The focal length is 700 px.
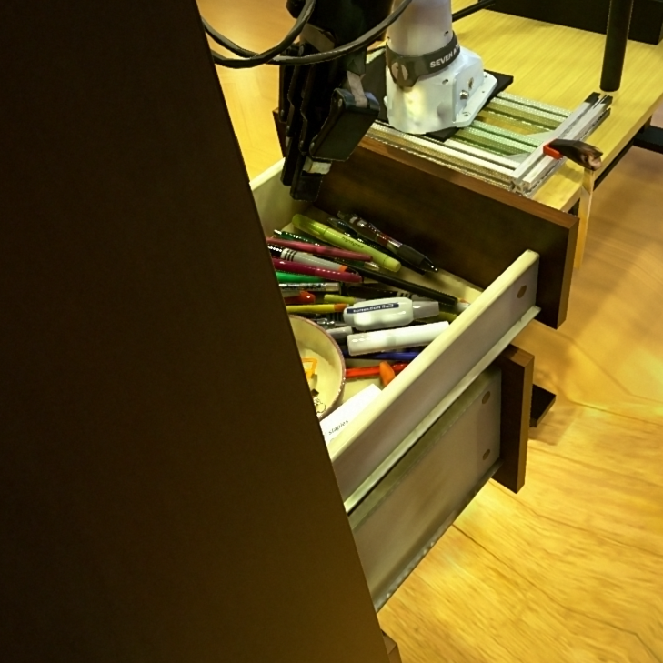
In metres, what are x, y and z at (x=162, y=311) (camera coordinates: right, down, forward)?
(-0.064, -0.008, 0.265)

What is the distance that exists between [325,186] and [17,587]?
0.562m

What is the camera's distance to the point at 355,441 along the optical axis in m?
0.497

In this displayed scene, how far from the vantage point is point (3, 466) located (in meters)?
0.243

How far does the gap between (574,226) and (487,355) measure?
0.128m

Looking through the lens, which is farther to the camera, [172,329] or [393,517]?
[393,517]

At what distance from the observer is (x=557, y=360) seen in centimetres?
180.7

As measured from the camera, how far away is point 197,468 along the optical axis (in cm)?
32.3

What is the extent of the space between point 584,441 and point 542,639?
47.4 centimetres

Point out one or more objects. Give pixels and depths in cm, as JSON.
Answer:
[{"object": "black pen", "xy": [439, 297], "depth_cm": 64.7}, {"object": "magenta pen", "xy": [295, 266], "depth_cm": 69.6}, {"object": "correction pen", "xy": [394, 310], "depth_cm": 63.4}, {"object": "board marker", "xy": [402, 341], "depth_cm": 61.0}]

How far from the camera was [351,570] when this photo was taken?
507mm

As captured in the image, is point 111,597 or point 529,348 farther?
point 529,348

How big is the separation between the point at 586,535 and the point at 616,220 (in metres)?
1.050

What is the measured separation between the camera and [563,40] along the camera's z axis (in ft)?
4.847

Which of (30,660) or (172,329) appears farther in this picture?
(30,660)

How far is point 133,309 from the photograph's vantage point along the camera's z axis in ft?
0.836

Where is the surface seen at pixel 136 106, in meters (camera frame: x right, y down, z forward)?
(-0.061, -0.070, 0.220)

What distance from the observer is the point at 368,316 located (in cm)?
63.6
